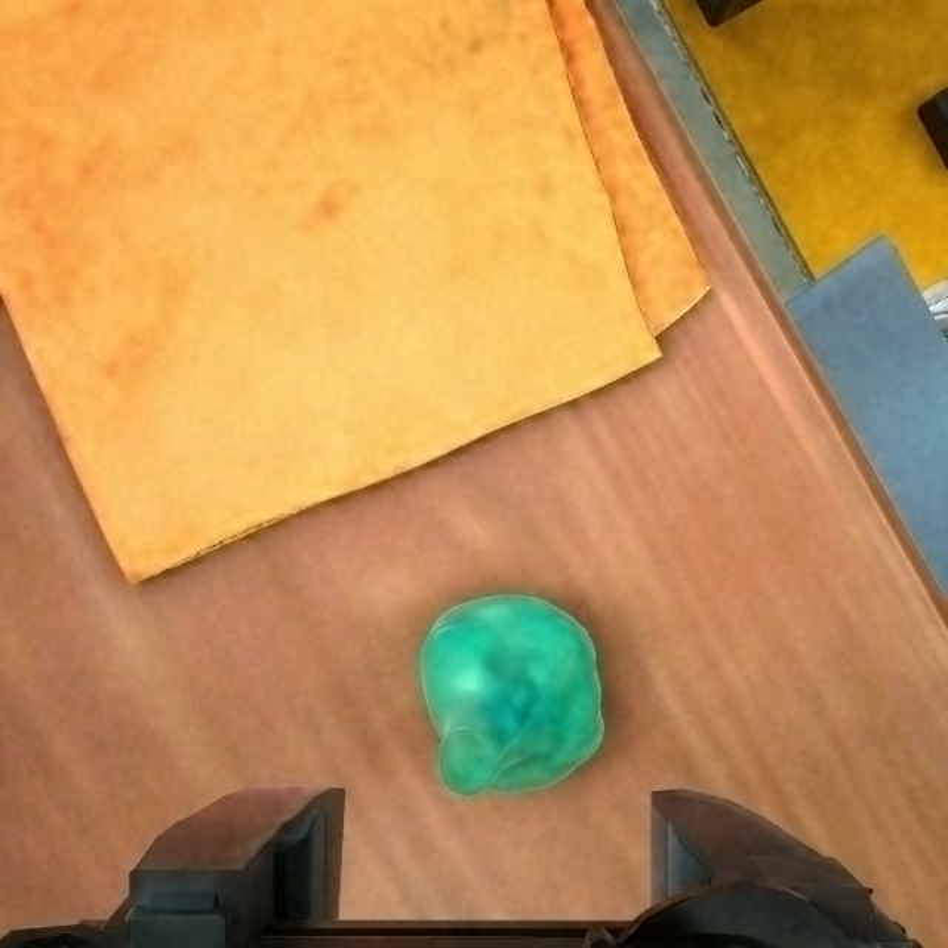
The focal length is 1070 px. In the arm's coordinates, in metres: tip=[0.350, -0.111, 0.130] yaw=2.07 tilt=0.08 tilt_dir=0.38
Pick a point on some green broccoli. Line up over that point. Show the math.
Green broccoli: pixel (535, 676)
Where the gripper would land: (490, 744)
Offset right in the image ≈ 0.010 m
Offset up in the image ≈ 0.010 m
Image right, in the arm's axes = (cos(yaw), sin(yaw)) = (cos(2.07), sin(2.07)) = (-0.479, 0.878)
Image up, in the arm's axes = (-sin(yaw), cos(yaw)) = (-0.878, -0.479)
Move = offset right × image right + offset up × image up = 0.010 × (-0.479, 0.878) + 0.010 × (-0.878, -0.479) = (-0.014, 0.004) m
Target = tip + move = (0.350, -0.111) + (-0.014, 0.004) = (0.336, -0.107) m
Length of the move = √((-0.014)² + 0.004²) = 0.015 m
Lined up before moving (within 0.02 m)? 0.015 < 0.02, so yes
